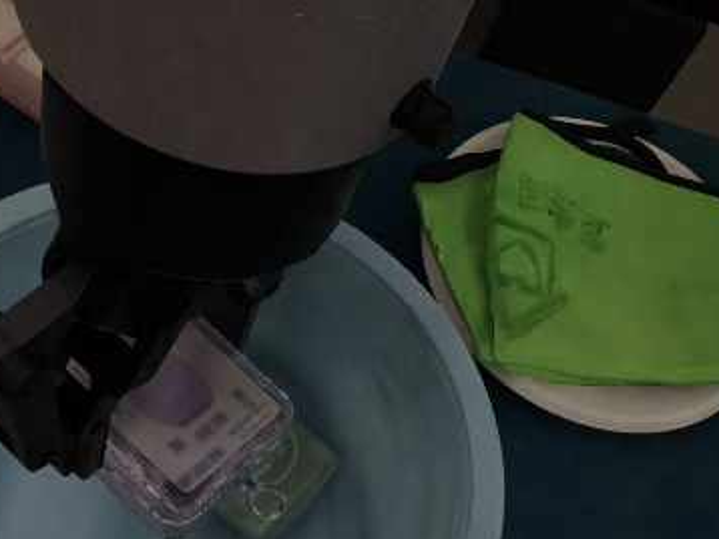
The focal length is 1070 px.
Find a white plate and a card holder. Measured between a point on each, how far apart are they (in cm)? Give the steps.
White plate: at (663, 409), depth ≈ 55.9 cm
Card holder: at (205, 457), depth ≈ 33.9 cm
Difference in the image plane ≈ 20.9 cm
Depth difference = 55.9 - 33.9 = 22.0 cm
Total distance = √(difference in the image plane² + depth difference²) = √(20.9² + 22.0²) = 30.3 cm
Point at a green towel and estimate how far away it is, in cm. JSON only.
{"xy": [555, 258], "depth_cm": 57.7}
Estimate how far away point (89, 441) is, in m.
0.32
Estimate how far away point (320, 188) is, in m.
0.22
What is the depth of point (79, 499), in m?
0.48
